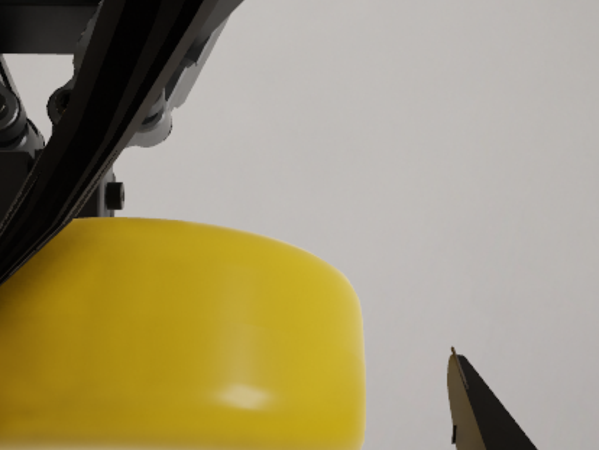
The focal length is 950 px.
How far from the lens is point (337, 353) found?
0.385 feet

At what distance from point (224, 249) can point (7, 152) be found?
8.2cm

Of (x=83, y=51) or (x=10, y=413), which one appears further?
(x=83, y=51)

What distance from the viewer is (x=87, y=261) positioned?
0.11m

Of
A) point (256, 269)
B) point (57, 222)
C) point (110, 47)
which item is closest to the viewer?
point (110, 47)

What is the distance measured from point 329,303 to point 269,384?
1.5cm

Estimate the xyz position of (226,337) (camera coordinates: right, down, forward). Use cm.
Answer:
(-0.8, 1.3, 10.6)

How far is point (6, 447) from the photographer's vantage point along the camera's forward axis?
0.11 meters

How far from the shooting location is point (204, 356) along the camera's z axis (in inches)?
4.11

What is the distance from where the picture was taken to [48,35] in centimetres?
19.5

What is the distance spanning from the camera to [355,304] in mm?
126

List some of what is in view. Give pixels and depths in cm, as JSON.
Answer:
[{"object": "yellow tape measure", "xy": [123, 385], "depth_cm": 10.1}]

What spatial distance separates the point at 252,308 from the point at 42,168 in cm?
3.3

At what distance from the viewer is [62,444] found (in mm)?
104

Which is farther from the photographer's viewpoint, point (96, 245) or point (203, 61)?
point (203, 61)

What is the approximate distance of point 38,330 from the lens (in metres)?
0.10

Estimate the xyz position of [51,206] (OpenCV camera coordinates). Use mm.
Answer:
(-23, -2, 88)
